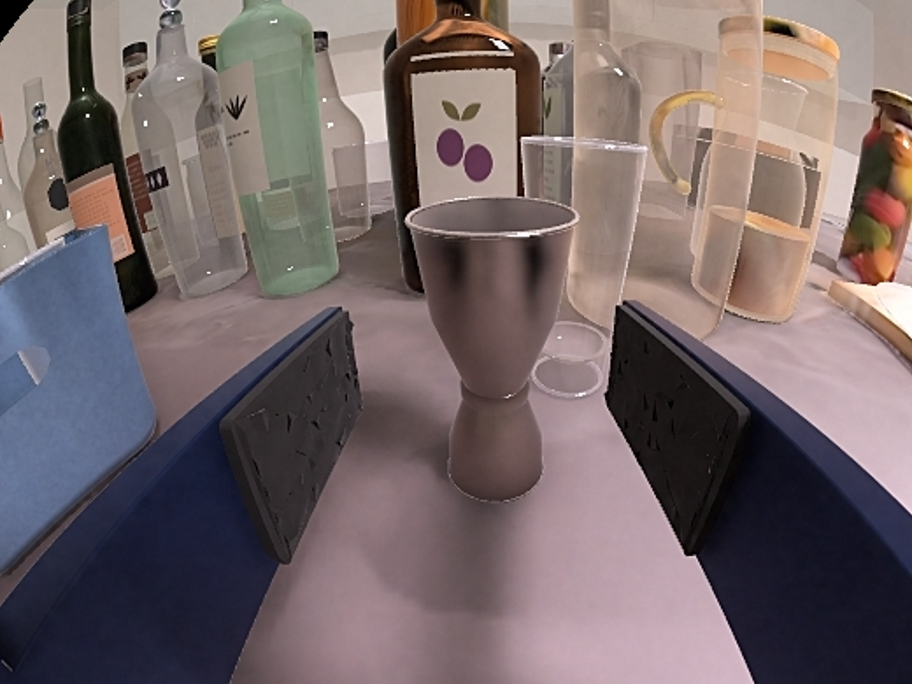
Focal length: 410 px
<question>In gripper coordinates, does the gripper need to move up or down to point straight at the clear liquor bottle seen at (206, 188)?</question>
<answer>Up.</answer>
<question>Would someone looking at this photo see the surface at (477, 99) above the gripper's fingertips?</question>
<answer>Yes.</answer>
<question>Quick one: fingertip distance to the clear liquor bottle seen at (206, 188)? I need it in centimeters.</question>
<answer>32.6 cm.</answer>
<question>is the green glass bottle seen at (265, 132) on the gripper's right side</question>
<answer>No.</answer>
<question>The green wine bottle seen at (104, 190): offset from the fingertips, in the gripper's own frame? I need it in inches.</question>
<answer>Left: 13.7 in, up: 3.9 in and forward: 7.8 in.</answer>
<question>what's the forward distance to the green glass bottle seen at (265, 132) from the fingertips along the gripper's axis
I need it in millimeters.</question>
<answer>172 mm.</answer>
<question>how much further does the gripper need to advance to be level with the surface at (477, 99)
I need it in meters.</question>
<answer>0.143 m.</answer>
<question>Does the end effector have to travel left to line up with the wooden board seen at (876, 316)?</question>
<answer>No.</answer>
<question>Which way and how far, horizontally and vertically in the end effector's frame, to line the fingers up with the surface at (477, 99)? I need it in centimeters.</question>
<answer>Left: 0.2 cm and up: 9.6 cm.</answer>
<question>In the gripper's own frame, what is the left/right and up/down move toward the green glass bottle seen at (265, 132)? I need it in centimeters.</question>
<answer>Left: 14.3 cm and up: 9.7 cm.</answer>
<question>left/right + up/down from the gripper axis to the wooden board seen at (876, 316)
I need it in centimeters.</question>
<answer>Right: 33.8 cm and down: 1.0 cm.</answer>
